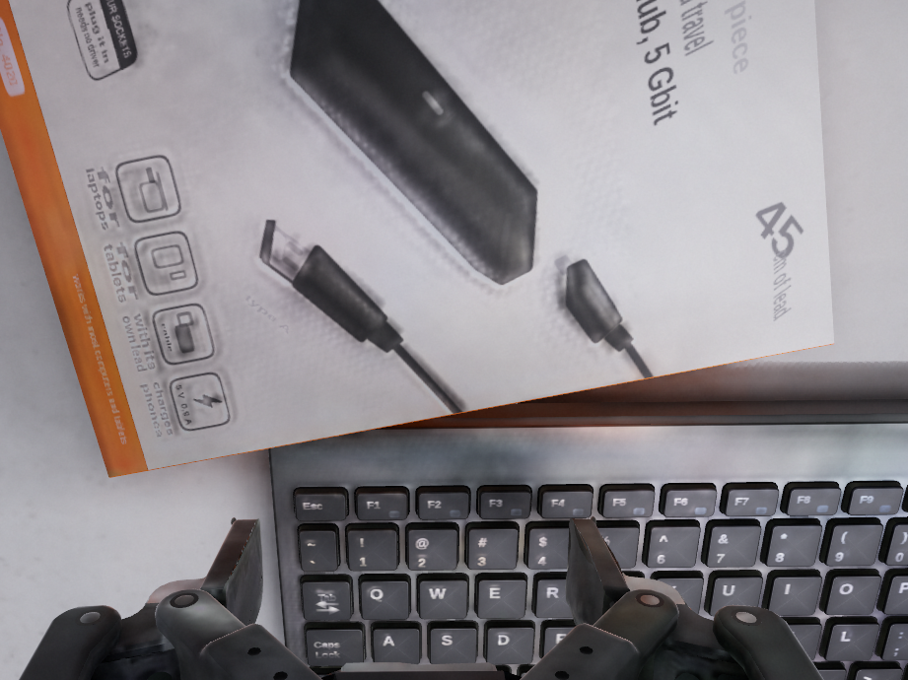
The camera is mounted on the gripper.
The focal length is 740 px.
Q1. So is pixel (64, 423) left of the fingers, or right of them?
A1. left

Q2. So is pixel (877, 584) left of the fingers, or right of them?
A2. right

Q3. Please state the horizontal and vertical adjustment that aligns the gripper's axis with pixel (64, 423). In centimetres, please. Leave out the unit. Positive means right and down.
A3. (-11.3, -2.4)

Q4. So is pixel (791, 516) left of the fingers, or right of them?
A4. right

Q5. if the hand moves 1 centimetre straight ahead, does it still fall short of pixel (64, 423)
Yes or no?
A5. yes

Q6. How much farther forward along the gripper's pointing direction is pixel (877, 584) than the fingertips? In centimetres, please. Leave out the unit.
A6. 1.0

